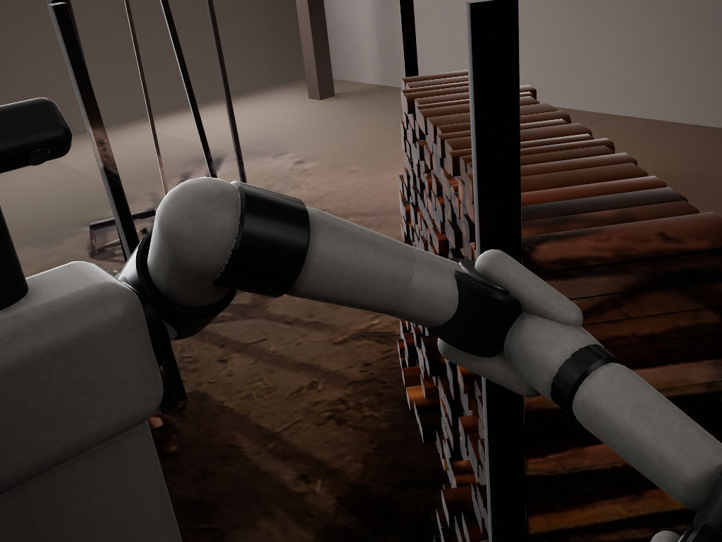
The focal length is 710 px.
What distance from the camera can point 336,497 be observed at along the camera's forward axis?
2.17m

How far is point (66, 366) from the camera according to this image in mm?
535

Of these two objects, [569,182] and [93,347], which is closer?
[93,347]

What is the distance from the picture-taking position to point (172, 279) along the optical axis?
0.57 m

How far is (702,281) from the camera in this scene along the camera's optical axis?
105.5 centimetres

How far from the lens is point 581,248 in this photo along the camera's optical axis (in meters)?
1.01

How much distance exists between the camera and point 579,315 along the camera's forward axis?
2.042 ft

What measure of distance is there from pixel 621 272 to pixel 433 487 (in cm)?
131.1

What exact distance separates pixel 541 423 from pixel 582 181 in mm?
428

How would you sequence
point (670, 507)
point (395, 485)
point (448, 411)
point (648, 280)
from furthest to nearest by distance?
point (395, 485), point (448, 411), point (670, 507), point (648, 280)

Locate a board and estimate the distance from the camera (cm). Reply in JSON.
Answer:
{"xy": [608, 249], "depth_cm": 101.3}

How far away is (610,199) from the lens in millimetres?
1155

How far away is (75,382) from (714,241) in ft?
2.90

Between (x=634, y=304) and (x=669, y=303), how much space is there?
54 millimetres

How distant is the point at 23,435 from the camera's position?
52.8 centimetres

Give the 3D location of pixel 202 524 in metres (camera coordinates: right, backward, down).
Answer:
(-0.480, -2.132, 0.763)

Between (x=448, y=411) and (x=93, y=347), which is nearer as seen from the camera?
(x=93, y=347)

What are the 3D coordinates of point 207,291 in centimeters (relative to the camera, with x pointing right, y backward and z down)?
(-12.7, -58.6, 1.7)
